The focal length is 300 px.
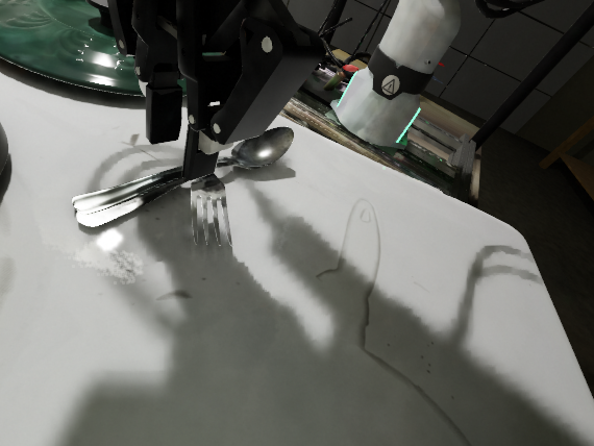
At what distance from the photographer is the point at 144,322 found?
149 mm

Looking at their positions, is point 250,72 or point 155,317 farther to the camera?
point 155,317

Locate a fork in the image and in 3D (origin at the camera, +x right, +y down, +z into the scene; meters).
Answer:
(202, 184), at (-0.071, -0.028, 0.226)

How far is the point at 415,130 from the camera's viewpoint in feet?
2.829

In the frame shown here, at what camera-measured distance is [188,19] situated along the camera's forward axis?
125 mm

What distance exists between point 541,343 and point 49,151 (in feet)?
1.269

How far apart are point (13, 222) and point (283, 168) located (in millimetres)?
195

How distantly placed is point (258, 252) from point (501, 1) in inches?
9.74

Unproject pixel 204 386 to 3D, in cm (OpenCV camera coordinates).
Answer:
(-4.4, 7.8, 14.0)

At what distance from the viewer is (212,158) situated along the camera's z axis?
187 millimetres

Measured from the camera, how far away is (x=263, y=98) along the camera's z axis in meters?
0.128

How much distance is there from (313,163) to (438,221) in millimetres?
138

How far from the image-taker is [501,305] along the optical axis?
0.256 m

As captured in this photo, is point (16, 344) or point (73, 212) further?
point (73, 212)

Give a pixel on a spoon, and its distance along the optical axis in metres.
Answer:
(83, 201), 0.176 metres

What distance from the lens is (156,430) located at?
4.81 inches

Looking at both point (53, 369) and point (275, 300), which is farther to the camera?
point (275, 300)

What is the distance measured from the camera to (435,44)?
509mm

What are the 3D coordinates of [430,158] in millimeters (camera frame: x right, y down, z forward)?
(299, -143, 705)
